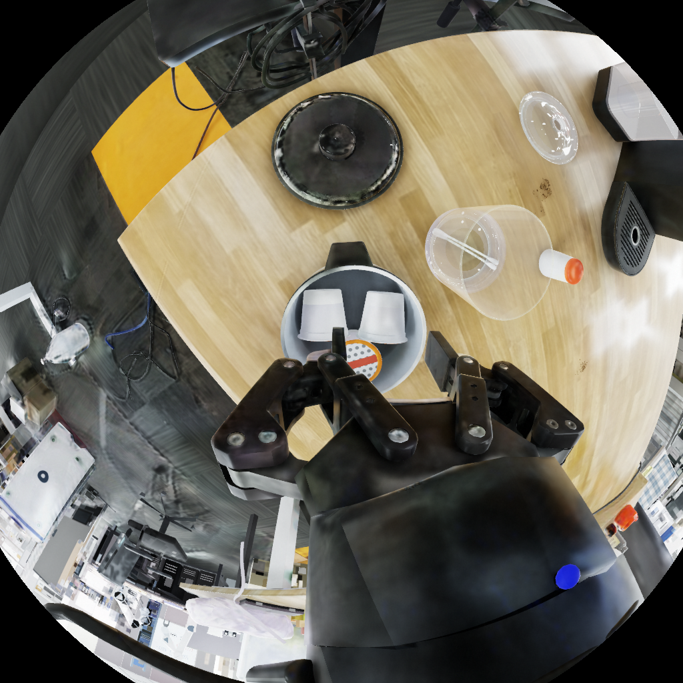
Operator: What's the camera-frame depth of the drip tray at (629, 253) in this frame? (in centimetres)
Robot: 21.4 cm
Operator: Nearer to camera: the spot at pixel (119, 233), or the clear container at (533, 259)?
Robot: the clear container at (533, 259)
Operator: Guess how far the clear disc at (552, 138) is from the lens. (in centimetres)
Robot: 17.9 cm
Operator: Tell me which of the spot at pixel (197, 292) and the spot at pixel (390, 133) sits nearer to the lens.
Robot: the spot at pixel (390, 133)
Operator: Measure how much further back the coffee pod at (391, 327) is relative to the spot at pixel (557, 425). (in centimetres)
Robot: 16.3 cm
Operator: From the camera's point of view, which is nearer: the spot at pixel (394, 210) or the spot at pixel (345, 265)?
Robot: the spot at pixel (345, 265)
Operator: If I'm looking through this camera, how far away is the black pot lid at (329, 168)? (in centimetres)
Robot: 20.9 cm
